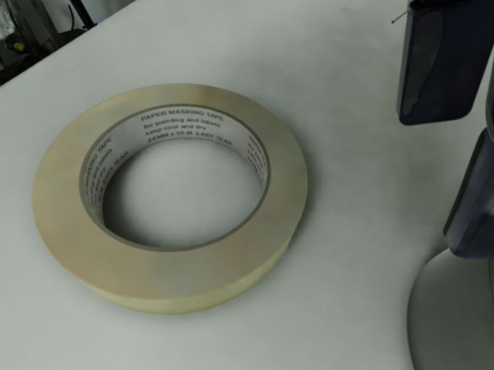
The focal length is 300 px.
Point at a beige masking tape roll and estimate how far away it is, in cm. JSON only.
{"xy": [162, 113], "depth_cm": 15.4}
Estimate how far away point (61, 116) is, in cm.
17.4
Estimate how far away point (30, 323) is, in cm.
11.3
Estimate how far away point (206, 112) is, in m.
0.16
